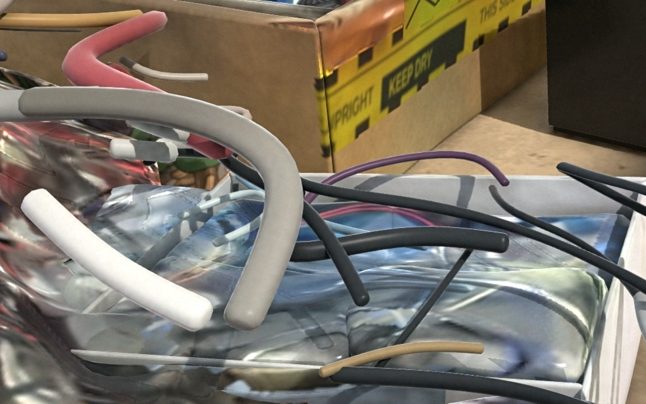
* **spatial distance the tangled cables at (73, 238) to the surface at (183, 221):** 10.4 centimetres
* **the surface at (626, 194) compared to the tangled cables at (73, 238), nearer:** The tangled cables at (73, 238)
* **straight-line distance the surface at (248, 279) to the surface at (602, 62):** 27.1 centimetres
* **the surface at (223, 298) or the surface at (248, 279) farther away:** The surface at (223, 298)
